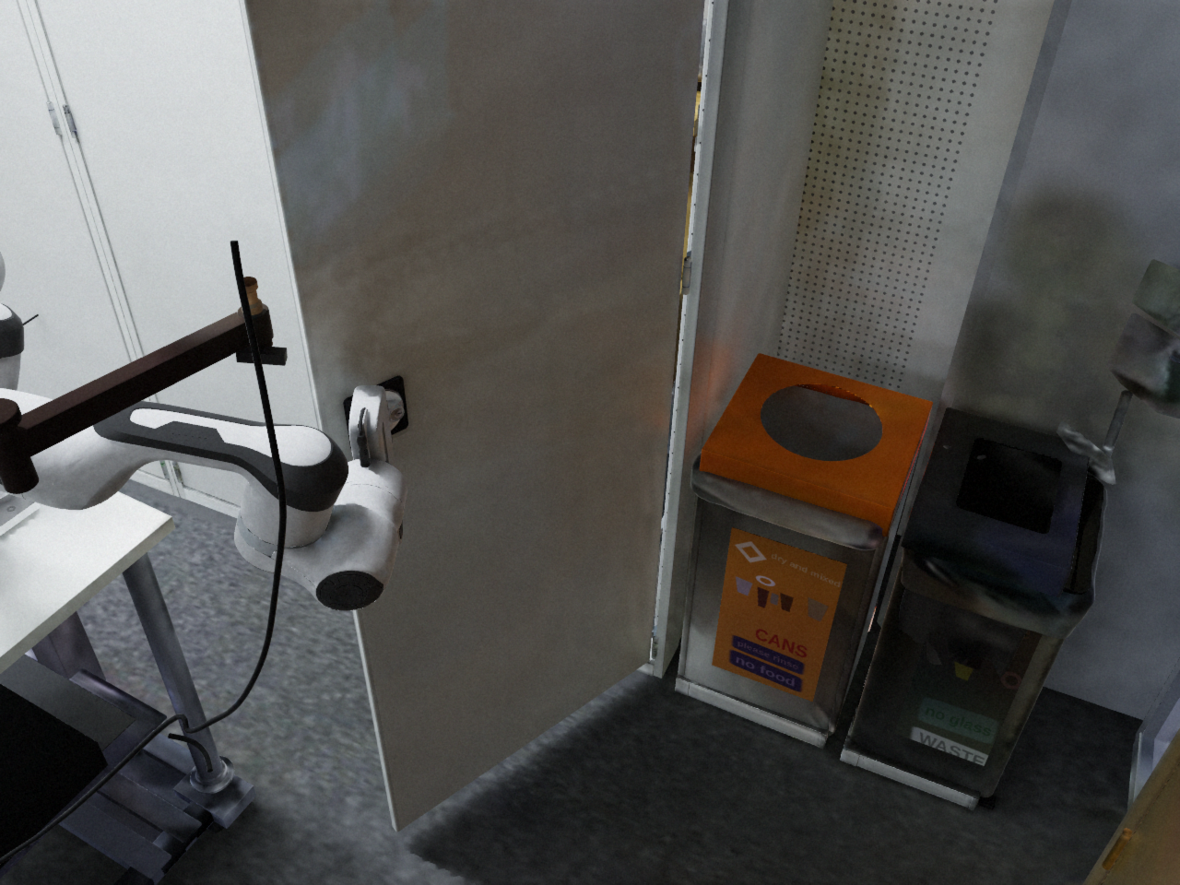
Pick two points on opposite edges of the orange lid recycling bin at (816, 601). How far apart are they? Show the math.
True size ≈ 34.8 cm
Opposite edges: (692, 542), (879, 594)
Size in pixels = √((879 - 692)² + (594 - 542)²) = 194 px
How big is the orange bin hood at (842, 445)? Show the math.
True size ≈ 33.7 cm
Opposite edges: (728, 404), (911, 470)
Size in pixels = √((911 - 728)² + (470 - 404)²) = 195 px
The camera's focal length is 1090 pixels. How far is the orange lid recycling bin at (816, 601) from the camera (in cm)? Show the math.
Distance from the camera = focal length × true size / size in pixels = 1090 × 34.8 / 194 = 195.5 cm
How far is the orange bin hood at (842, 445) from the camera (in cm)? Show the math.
Distance from the camera = focal length × true size / size in pixels = 1090 × 33.7 / 195 = 188.4 cm
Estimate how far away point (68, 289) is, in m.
2.410
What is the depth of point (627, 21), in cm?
135.2
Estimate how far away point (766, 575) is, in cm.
199.0
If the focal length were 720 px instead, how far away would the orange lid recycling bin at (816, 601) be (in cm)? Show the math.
Distance from the camera = focal length × true size / size in pixels = 720 × 34.8 / 194 = 129.2 cm
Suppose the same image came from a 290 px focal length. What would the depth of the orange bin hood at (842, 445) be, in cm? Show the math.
Distance from the camera = focal length × true size / size in pixels = 290 × 33.7 / 195 = 50.1 cm
